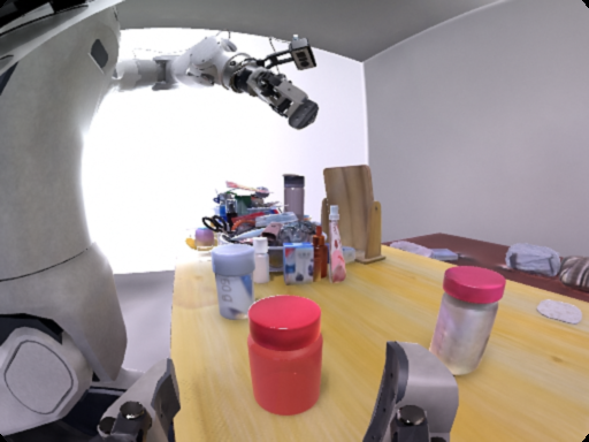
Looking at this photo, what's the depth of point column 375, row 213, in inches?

around 22.2 inches

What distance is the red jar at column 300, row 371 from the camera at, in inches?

around 6.0 inches

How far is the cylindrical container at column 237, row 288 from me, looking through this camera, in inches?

around 12.1 inches

